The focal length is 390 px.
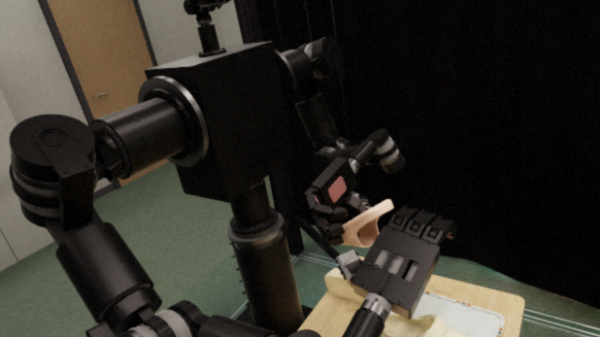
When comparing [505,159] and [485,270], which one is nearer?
[505,159]

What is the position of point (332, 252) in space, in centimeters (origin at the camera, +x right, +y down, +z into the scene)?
(21.1, 54.6, 250.4)

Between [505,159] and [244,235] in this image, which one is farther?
[505,159]

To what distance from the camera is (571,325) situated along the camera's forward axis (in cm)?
180.9

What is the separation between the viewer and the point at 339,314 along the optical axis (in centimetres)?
129.3

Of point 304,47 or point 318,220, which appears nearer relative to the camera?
point 318,220

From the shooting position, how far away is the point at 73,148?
646 mm

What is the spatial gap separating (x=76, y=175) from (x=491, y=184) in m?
1.955

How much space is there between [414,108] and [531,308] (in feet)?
3.841

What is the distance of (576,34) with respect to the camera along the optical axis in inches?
60.94

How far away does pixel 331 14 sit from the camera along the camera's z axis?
2.207 metres

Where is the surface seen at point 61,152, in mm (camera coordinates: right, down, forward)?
(-390, -25, 632)

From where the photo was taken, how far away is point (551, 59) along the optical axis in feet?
5.446

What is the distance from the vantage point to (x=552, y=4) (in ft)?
5.196

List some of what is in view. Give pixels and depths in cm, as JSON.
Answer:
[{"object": "slipper", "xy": [352, 225], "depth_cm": 97.6}]

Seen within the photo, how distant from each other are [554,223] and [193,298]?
2.074m

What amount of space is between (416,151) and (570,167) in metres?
0.724

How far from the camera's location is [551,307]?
1948 mm
